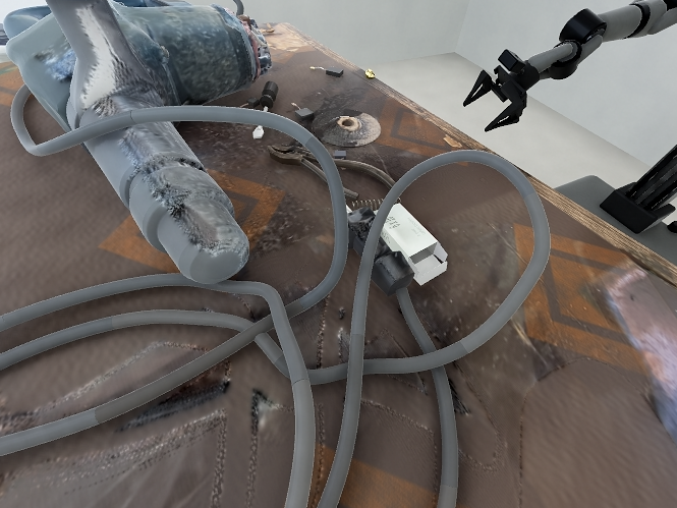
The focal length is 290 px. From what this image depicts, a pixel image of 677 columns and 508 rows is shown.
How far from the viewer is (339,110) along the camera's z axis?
0.368m

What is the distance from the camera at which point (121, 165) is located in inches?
8.05

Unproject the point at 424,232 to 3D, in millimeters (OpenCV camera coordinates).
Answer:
(70, -16, 224)

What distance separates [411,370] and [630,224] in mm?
1274

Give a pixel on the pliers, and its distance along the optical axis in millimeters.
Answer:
(293,157), 295 millimeters

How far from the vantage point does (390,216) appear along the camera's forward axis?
0.769 feet

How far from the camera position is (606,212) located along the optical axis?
100.1 centimetres

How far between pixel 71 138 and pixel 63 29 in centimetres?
6.9

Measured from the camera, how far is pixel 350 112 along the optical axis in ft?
1.200

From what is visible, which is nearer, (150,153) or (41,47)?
(150,153)

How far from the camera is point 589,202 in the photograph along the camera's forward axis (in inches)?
40.66

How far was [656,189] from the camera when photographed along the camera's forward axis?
33.86 inches

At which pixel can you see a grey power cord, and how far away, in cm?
[354,231], 21.5 cm

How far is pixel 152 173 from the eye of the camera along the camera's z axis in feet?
0.641

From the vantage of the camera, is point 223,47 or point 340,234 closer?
point 340,234

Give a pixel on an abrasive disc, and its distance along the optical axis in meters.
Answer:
(331,130), 0.338 meters

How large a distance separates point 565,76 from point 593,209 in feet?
2.161

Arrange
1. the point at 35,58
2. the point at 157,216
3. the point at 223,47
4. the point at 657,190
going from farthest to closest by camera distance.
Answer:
the point at 657,190, the point at 223,47, the point at 35,58, the point at 157,216

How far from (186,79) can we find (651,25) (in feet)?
3.178

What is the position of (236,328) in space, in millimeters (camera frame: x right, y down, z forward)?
(-63, 48, 190)
